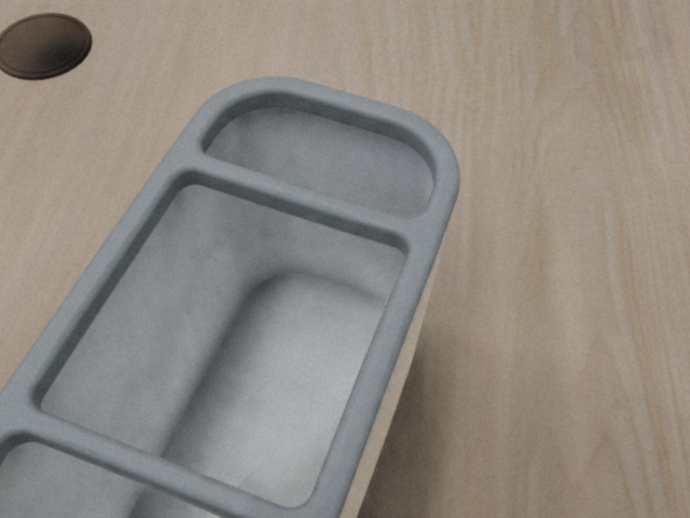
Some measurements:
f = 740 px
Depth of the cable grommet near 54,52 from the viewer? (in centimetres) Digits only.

37.7

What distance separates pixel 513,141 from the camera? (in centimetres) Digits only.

34.9

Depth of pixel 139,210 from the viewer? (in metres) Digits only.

0.188

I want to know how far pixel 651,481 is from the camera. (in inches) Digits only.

10.3

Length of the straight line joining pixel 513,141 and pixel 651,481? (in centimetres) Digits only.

16.4

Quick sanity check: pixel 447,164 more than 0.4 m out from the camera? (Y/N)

N.

